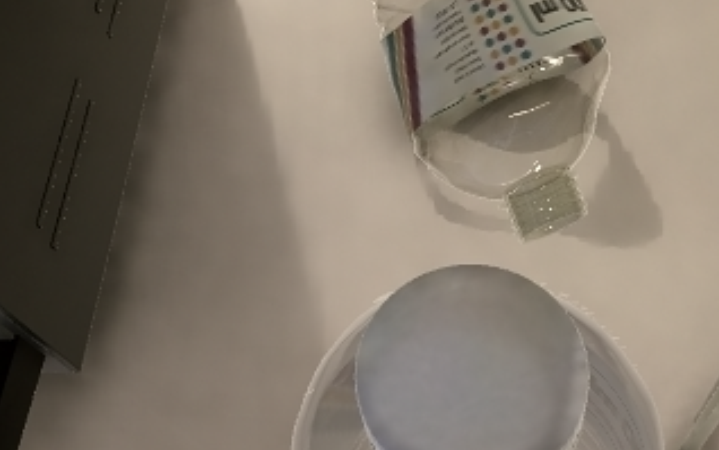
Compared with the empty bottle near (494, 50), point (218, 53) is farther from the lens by 67 mm.
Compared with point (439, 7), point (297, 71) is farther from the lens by 57 mm.
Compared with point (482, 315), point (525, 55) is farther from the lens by 204 mm.
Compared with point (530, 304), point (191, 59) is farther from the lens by 275 mm.
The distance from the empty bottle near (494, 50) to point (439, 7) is 24 mm.
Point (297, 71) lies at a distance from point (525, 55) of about 103 mm.
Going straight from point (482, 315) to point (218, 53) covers 296 mm.
